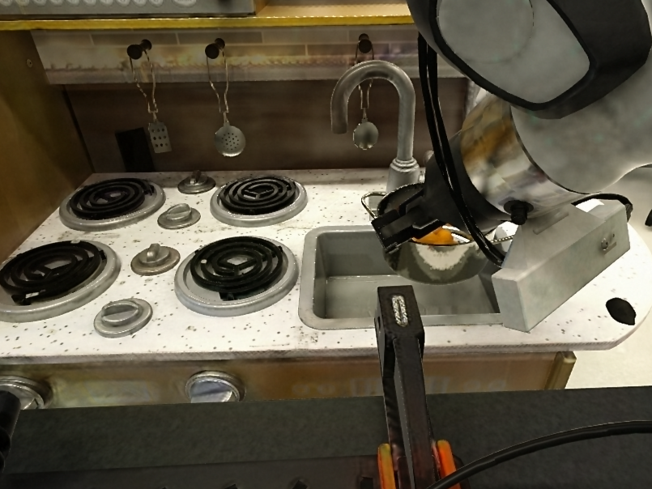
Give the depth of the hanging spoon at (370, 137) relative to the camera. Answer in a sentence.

From the viewpoint of this photo, the hanging spoon at (370, 137) is 66.2 centimeters away.

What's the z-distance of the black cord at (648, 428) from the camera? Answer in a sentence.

The image puts the black cord at (648, 428) at a depth of 12.4 centimeters.

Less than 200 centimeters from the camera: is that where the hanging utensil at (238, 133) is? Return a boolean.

true

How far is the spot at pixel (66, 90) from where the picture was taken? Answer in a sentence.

Seen from the camera, the spot at pixel (66, 90) lies at a depth of 69.5 centimeters.

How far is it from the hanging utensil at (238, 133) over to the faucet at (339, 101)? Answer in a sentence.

The actual distance between the hanging utensil at (238, 133) and the faucet at (339, 101) is close to 19.2 centimeters.

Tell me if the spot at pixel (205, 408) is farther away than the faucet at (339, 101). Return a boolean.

false

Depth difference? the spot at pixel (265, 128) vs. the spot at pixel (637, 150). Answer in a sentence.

Depth-wise, the spot at pixel (265, 128) exceeds the spot at pixel (637, 150) by 50.3 centimeters.

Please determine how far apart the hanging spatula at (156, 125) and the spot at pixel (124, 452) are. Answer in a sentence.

Between the hanging spatula at (156, 125) and the spot at pixel (124, 452), the distance is 53.8 centimeters.

